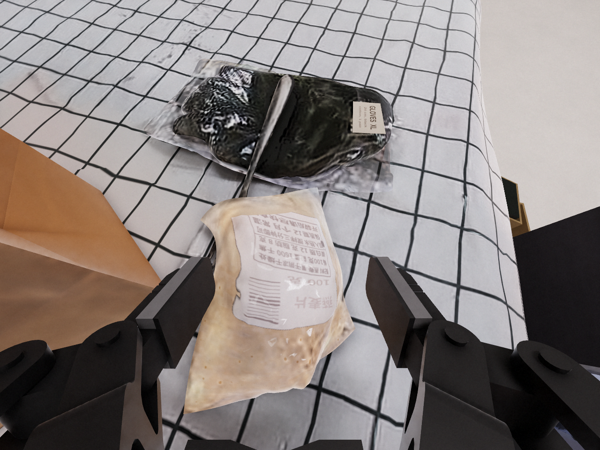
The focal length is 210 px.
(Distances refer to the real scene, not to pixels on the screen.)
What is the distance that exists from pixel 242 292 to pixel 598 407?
0.366 feet

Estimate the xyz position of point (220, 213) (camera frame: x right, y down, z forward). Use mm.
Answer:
(-55, -8, 149)

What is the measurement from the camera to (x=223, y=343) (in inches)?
4.38

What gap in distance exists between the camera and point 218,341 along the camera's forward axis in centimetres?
11.3

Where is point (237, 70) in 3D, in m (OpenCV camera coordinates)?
(-0.063, -0.157, 0.218)

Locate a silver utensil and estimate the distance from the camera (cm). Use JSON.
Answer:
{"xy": [278, 108], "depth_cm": 18.5}

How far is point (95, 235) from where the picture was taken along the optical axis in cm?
15.2

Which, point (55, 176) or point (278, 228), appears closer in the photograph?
point (278, 228)

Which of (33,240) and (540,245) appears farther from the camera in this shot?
(540,245)

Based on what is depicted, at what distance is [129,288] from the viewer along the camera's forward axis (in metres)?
0.130

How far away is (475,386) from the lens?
45 mm

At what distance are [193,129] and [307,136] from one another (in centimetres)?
10.2

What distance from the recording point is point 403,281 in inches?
3.06

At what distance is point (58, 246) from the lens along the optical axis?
120mm

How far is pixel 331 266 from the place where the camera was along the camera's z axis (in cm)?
11.9

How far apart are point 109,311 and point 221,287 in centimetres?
7.2

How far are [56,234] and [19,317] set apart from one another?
5.7 centimetres

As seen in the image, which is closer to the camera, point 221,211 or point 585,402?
point 585,402
